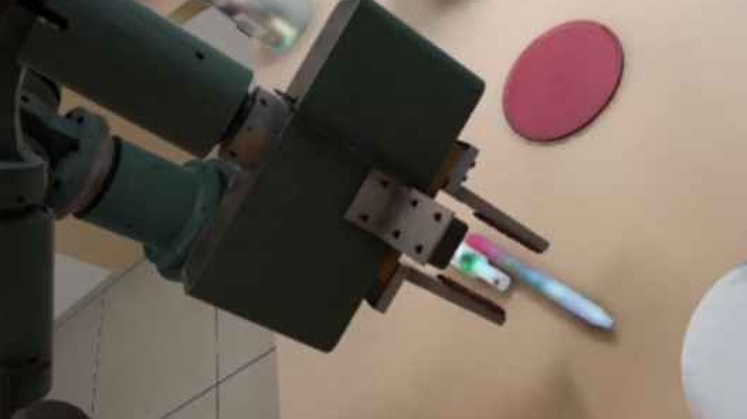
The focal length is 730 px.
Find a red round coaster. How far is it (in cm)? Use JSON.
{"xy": [545, 109], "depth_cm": 50.4}
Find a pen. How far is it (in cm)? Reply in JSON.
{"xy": [564, 295], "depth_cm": 42.8}
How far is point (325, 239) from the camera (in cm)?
33.3
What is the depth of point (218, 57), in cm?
31.2
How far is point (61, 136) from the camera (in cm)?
73.7
